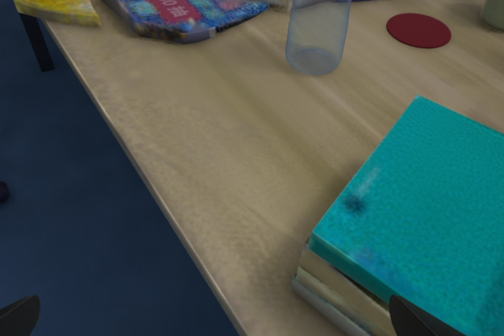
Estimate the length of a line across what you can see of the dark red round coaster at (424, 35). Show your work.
Actual size: about 9.1 cm
Opposite edges: (387, 22), (450, 38)
Size in pixels = sqrt((450 - 387)^2 + (38 - 22)^2) = 65 px
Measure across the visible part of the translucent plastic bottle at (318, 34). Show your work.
Actual size: about 7.0 cm
Opposite edges: (287, 31), (345, 38)
Size in pixels = sqrt((345 - 287)^2 + (38 - 31)^2) = 58 px
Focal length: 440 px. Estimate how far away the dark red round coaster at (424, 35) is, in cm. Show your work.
Distance from the camera = focal length * actual size / size in pixels = 440 * 9.1 / 65 = 61.6 cm
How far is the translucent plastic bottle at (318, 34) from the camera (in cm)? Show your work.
Distance from the camera = focal length * actual size / size in pixels = 440 * 7.0 / 58 = 53.1 cm
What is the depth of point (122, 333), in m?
1.067
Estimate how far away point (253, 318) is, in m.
0.353
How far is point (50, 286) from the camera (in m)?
1.143
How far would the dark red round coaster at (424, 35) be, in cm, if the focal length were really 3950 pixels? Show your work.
Distance from the camera = focal length * actual size / size in pixels = 3950 * 9.1 / 65 = 553.0 cm
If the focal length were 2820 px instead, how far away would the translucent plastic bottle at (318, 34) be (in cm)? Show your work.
Distance from the camera = focal length * actual size / size in pixels = 2820 * 7.0 / 58 = 340.3 cm
